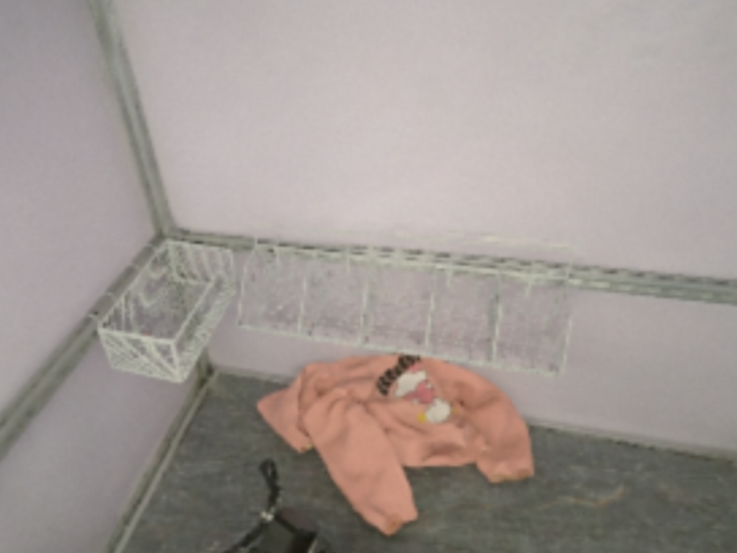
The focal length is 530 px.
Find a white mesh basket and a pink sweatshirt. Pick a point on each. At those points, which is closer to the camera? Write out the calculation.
White mesh basket: pixel (142, 283), depth ≈ 99.1 cm
Pink sweatshirt: pixel (434, 397), depth ≈ 109.2 cm
Depths: 99.1 < 109.2
Closer to the camera: white mesh basket
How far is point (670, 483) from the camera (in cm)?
101.6
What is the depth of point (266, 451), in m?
1.137
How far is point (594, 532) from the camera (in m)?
0.959
